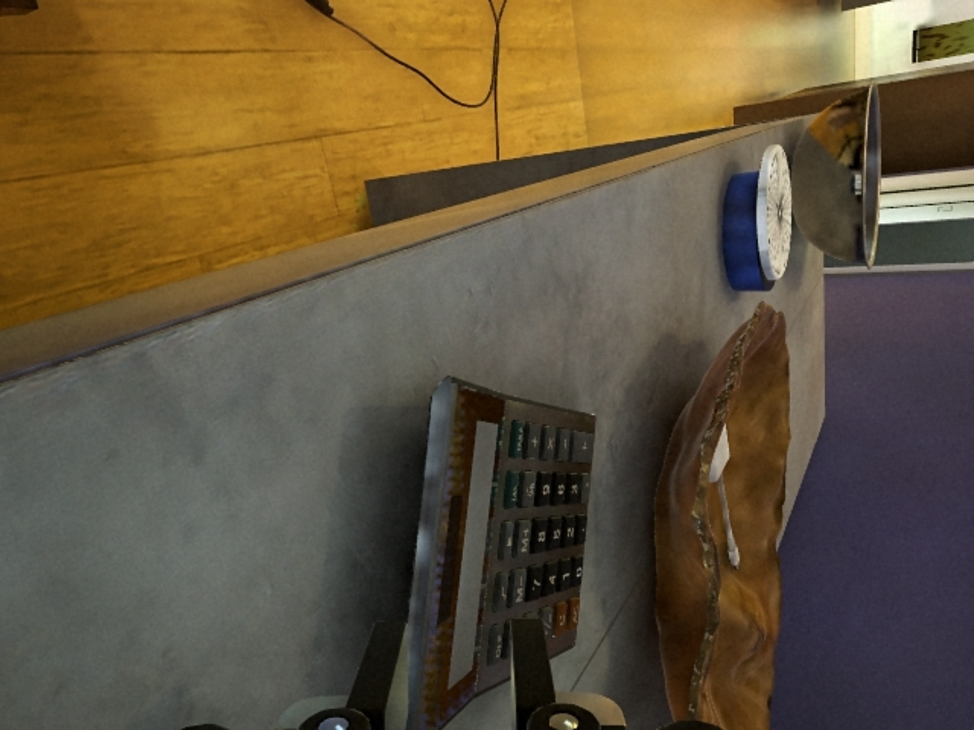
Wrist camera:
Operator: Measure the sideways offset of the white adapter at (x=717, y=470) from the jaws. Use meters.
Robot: 0.156 meters right
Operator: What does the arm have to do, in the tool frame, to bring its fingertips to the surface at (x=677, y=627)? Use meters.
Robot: 0.114 meters right; 0.098 meters down; 0.229 meters forward
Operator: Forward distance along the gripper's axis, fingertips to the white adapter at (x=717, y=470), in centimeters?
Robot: 29.7 centimeters
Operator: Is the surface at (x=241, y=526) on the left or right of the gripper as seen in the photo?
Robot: Left
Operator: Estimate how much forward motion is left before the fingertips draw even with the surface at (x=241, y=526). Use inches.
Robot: 0.5 inches
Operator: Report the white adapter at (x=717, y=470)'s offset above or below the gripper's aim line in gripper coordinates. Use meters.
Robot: 0.024 meters down
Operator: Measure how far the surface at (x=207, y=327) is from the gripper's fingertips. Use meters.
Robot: 0.095 meters
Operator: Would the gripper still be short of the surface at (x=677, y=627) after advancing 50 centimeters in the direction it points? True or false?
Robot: False
